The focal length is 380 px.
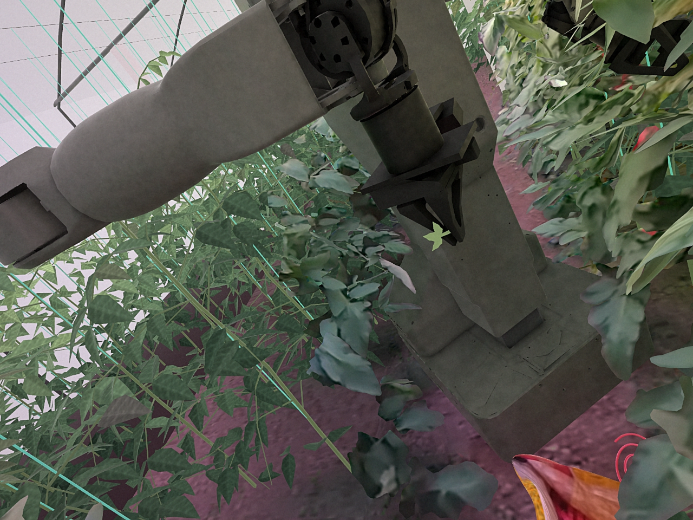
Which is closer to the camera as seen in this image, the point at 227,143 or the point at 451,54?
the point at 227,143

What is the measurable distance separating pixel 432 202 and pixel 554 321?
0.808m

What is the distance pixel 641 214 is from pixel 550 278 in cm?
55.3

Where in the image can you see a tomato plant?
[653, 220]

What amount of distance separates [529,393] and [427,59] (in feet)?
2.411

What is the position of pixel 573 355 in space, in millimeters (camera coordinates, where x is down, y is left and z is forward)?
(218, -520, 882)

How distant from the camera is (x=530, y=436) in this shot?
0.917 metres

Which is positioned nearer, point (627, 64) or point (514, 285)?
point (627, 64)

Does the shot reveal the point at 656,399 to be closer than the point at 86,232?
No

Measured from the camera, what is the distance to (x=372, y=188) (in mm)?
362

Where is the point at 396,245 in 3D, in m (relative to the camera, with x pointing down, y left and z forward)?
(-0.042, -0.143, 1.114)

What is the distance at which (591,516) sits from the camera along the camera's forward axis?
655 mm

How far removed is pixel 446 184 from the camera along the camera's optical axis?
1.109 feet

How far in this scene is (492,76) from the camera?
1.486m

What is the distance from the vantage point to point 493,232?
0.852 meters

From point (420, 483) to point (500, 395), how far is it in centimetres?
27.2

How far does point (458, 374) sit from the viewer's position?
101.2 cm

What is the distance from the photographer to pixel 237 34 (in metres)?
0.287
